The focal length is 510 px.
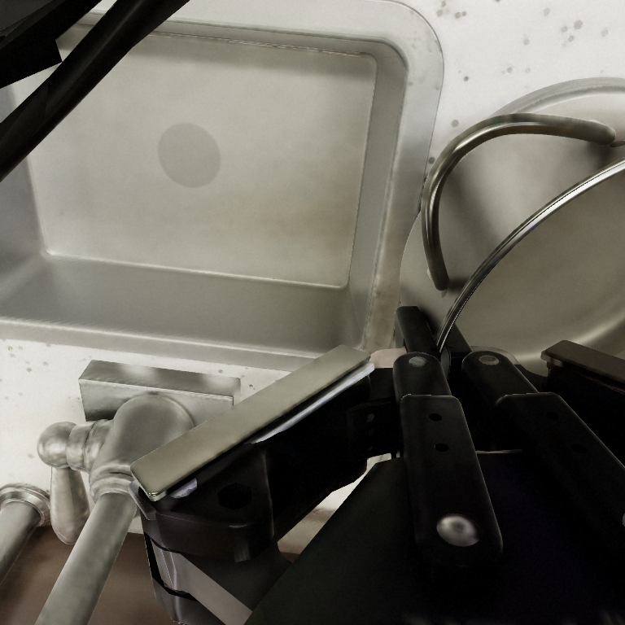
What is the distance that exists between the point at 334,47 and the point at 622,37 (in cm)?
12.7

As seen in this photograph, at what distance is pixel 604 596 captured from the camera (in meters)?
0.067

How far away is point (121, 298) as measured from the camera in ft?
1.034

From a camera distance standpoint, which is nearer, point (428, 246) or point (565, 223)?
point (428, 246)

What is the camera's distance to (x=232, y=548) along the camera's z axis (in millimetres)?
79

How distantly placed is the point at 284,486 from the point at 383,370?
0.042 meters

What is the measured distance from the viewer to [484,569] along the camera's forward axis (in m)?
0.066

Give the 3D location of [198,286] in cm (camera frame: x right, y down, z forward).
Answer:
(-7.4, -1.7, 33.1)

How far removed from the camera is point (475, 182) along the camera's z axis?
0.492 ft

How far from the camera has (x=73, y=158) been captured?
1.019ft

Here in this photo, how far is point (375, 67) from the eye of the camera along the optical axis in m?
0.272

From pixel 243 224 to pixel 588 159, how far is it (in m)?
0.230

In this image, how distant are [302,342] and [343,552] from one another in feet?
0.727

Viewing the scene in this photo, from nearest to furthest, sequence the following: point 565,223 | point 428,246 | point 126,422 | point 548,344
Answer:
point 428,246 → point 565,223 → point 548,344 → point 126,422

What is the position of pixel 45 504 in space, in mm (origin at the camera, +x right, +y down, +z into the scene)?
(-193, 139, 368)

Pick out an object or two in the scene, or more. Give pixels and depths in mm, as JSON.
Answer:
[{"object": "tap lever", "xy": [63, 439], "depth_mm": 273}, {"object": "tap spout", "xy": [87, 564], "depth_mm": 216}]

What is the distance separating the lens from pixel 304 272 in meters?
0.337

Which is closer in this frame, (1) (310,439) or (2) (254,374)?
(1) (310,439)
